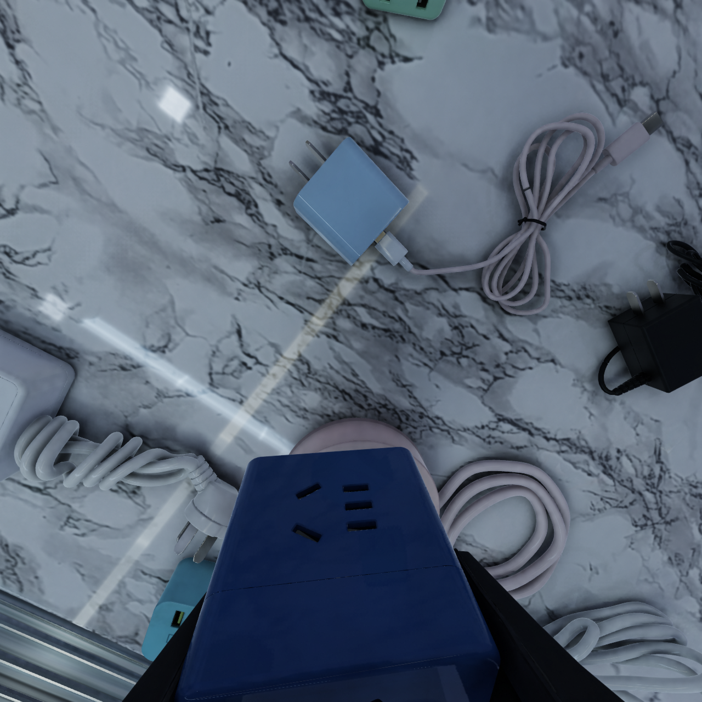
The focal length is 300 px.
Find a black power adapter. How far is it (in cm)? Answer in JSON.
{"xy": [666, 334], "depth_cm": 17.0}
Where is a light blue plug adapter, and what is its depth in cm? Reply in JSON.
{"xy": [337, 204], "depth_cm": 14.4}
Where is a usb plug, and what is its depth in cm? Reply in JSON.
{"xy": [387, 250], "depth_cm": 16.0}
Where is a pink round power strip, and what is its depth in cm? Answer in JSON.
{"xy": [357, 428], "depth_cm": 18.2}
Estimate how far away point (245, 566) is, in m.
0.068
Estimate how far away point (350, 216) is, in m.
0.145
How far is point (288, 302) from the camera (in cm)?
17.8
